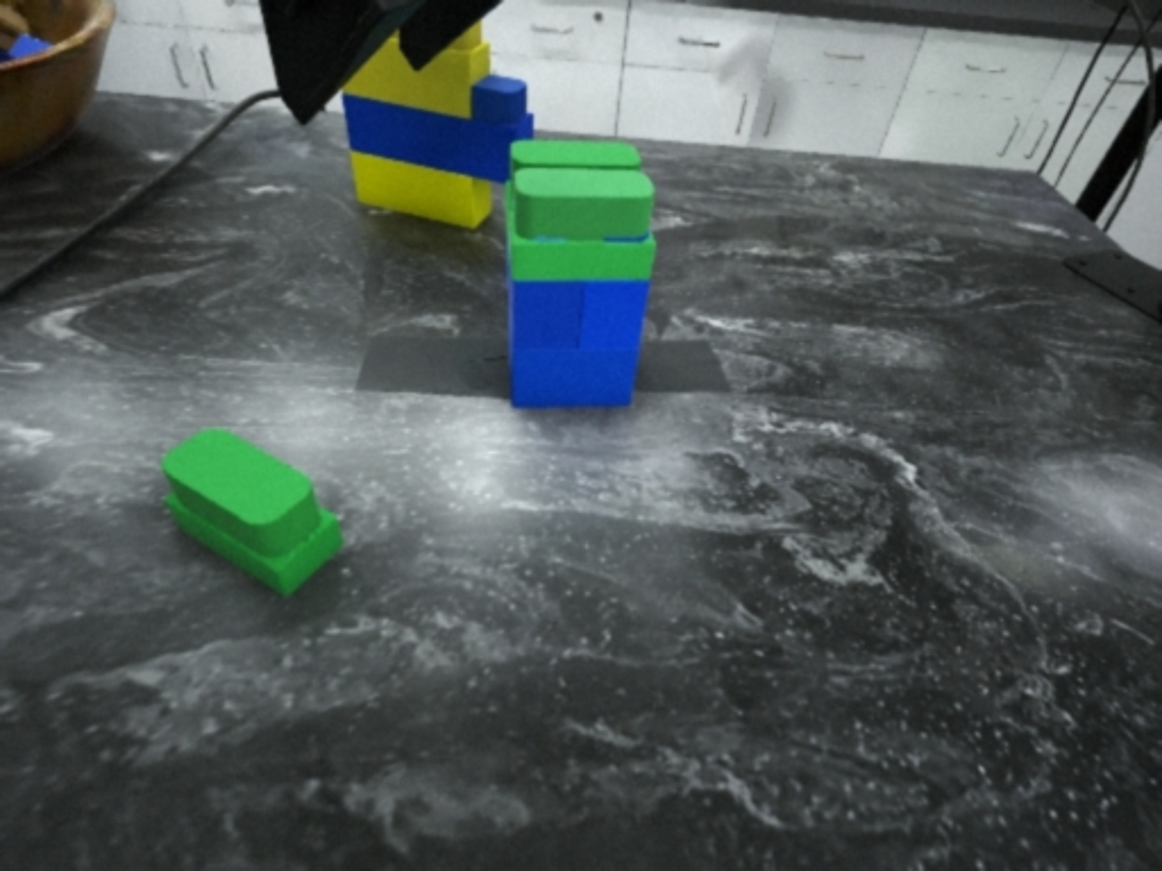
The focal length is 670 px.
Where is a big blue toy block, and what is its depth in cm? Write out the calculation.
Location: (552, 368)
Edge pixels: (508, 359), (637, 359)
Apparent size = 637 - 508 = 129 px
Actual size ≈ 6.5 cm
Depth = focal length * actual size / apparent size = 670 * 6.5 / 129 = 33.8 cm
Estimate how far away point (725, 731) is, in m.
0.238
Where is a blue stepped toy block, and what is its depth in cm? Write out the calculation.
Location: (398, 137)
Edge pixels: (347, 129), (533, 129)
Apparent size = 533 - 347 = 186 px
Actual size ≈ 13.1 cm
Depth = focal length * actual size / apparent size = 670 * 13.1 / 186 = 47.2 cm
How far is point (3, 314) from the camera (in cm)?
37.7
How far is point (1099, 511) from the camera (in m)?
0.330
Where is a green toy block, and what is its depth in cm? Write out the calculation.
Location: (266, 504)
Edge pixels: (168, 453), (329, 557)
Apparent size = sqrt((329 - 168)^2 + (557 - 453)^2) = 192 px
Actual size ≈ 7.2 cm
Depth = focal length * actual size / apparent size = 670 * 7.2 / 192 = 25.1 cm
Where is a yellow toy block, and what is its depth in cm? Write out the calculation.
Location: (432, 200)
Edge pixels: (354, 177), (490, 206)
Apparent size = sqrt((490 - 354)^2 + (206 - 177)^2) = 139 px
Actual size ≈ 10.1 cm
Depth = focal length * actual size / apparent size = 670 * 10.1 / 139 = 48.7 cm
